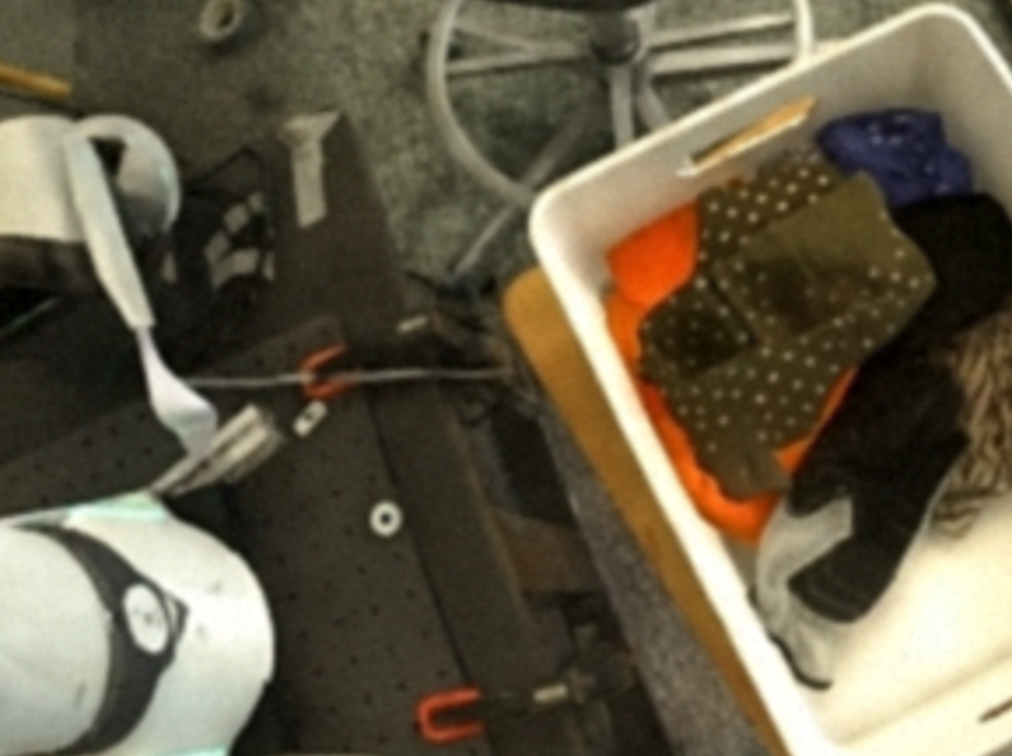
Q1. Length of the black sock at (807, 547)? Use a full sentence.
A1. Measured end to end, the black sock at (807, 547) is approximately 0.202 m.

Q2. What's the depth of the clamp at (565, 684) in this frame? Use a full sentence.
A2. Measured from the camera, the clamp at (565, 684) is 0.520 m away.

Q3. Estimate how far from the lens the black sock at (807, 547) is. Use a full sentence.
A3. The distance between the camera and the black sock at (807, 547) comes out to 0.587 m.

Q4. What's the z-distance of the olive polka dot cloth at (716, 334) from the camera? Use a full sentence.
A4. Along the camera's viewing axis, the olive polka dot cloth at (716, 334) is 0.576 m out.

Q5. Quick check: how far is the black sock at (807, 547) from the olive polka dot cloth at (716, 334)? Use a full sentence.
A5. The actual distance between the black sock at (807, 547) and the olive polka dot cloth at (716, 334) is close to 0.141 m.

